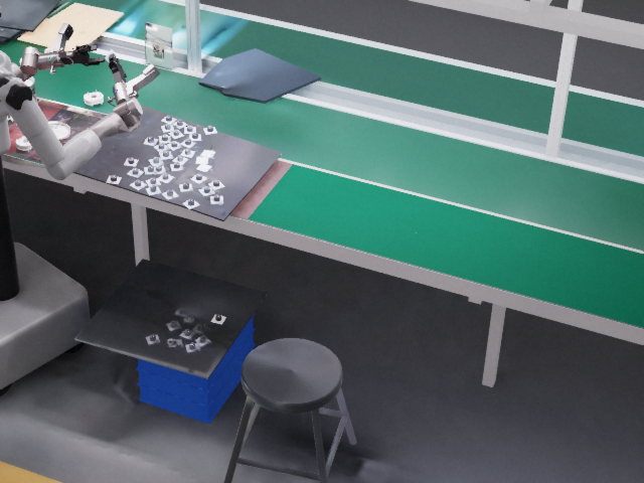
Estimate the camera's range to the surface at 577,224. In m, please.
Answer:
4.28 meters
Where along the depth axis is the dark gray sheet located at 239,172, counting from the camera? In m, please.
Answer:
4.39 meters
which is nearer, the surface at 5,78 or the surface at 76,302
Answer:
the surface at 5,78
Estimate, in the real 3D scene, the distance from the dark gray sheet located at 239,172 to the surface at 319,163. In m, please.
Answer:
0.31 meters
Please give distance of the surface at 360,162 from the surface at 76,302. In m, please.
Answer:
1.14 meters
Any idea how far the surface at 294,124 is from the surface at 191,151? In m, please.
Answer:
0.46 meters
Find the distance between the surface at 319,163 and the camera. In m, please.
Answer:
4.54 meters
